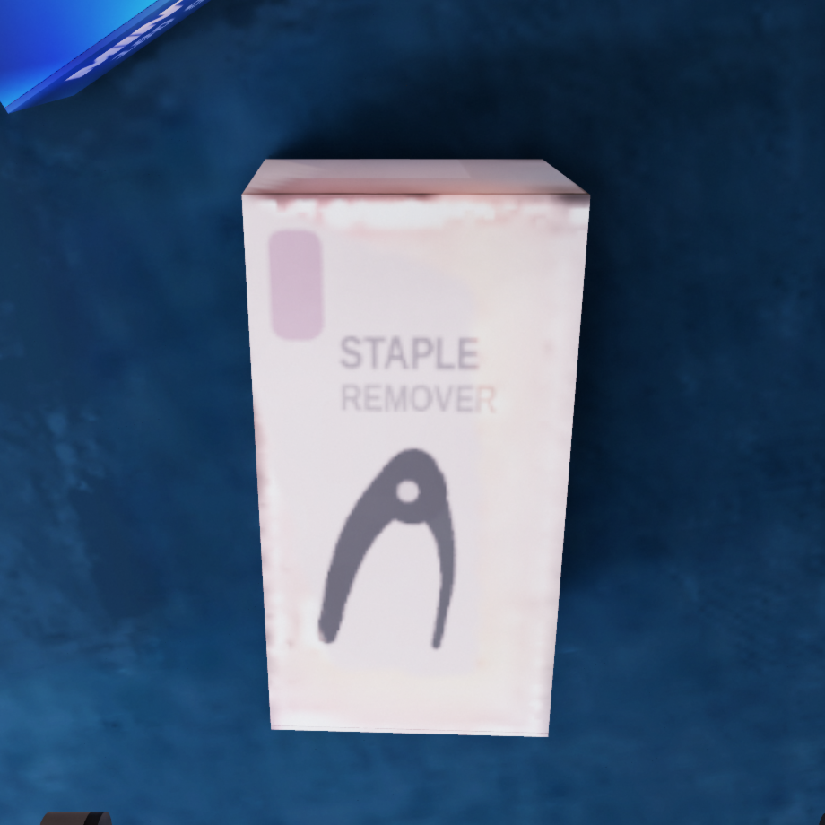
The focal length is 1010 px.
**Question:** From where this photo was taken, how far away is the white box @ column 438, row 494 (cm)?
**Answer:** 21.7

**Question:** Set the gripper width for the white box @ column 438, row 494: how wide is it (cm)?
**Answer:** 6.6

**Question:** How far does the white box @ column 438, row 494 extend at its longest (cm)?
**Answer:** 13.2

